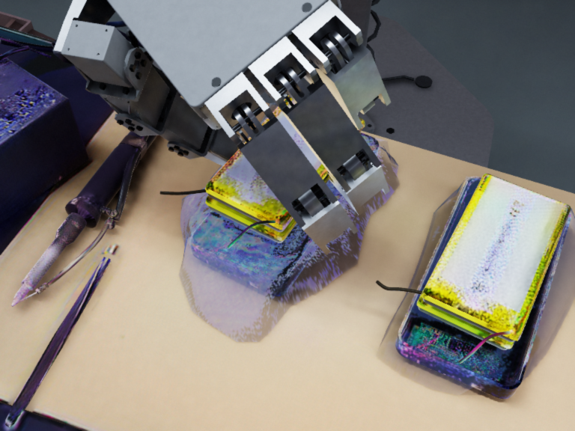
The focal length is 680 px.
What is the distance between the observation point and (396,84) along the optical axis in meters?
1.104

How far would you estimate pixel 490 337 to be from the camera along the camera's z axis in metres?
0.381

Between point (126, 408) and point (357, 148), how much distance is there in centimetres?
20.4

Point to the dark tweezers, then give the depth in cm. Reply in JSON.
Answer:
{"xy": [69, 319], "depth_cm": 43.4}

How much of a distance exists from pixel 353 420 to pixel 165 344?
0.126 metres

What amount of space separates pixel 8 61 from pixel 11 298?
176mm

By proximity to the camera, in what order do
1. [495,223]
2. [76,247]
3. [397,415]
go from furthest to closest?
[76,247]
[495,223]
[397,415]

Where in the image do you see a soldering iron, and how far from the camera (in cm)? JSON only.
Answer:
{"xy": [92, 211], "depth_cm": 47.0}

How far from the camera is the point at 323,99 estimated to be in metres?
0.343

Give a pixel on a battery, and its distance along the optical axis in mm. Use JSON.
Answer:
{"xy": [467, 277], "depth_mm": 407}

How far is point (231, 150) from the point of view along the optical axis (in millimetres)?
456

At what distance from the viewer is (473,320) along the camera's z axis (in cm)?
39.3

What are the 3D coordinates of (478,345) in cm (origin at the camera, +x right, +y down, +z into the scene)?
(10.7, 7.3, 38.1)

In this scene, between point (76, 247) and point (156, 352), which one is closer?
point (156, 352)

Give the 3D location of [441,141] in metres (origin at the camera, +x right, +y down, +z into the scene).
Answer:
(0.232, -0.111, 1.025)

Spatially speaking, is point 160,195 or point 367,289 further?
point 160,195

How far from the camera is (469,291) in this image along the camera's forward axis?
1.314 feet

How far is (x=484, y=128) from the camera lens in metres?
1.043

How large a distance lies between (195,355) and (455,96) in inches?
31.11

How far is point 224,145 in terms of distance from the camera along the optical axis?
453 mm
